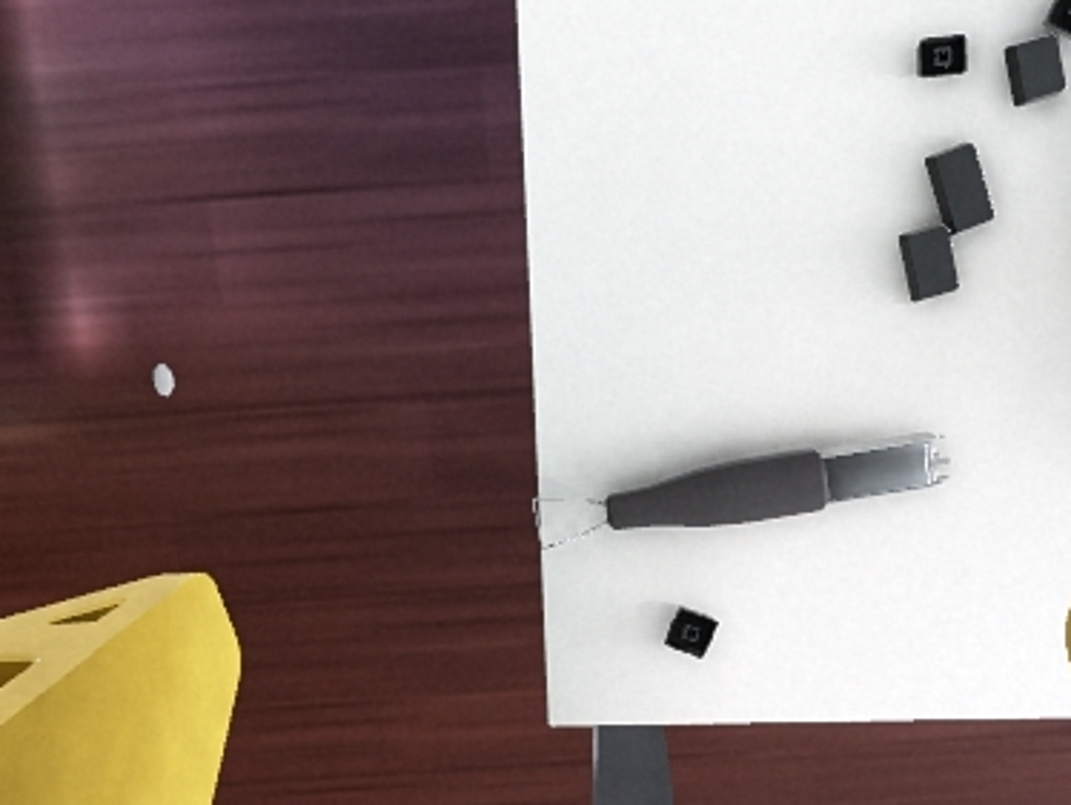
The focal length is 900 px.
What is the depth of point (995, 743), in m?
1.192
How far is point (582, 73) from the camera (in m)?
0.340
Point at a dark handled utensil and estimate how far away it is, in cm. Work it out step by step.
Location: (720, 494)
Edge pixels: (607, 513), (938, 457)
Apparent size = √((938 − 607)² + (513 − 457)²) = 336 px
Real size ≈ 13.1 cm
Depth = focal length × real size ÷ apparent size = 900 × 13.1 ÷ 336 = 35.1 cm
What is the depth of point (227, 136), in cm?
104.7
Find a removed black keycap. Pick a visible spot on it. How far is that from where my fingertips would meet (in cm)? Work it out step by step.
Where the fingertips would meet: pixel (641, 590), depth ≈ 9.7 cm
Removed black keycap: pixel (969, 207), depth ≈ 34.2 cm
Ahead = object depth − fingertip depth = 34.2 − 9.7 = 24.5 cm
Right of the fingertips ≈ 13.7 cm
Down from the fingertips ≈ -10.6 cm
Total distance = √(ahead² + right² + down²) = √(24.5² + 13.7² + (-10.6)²) = 30.0 cm
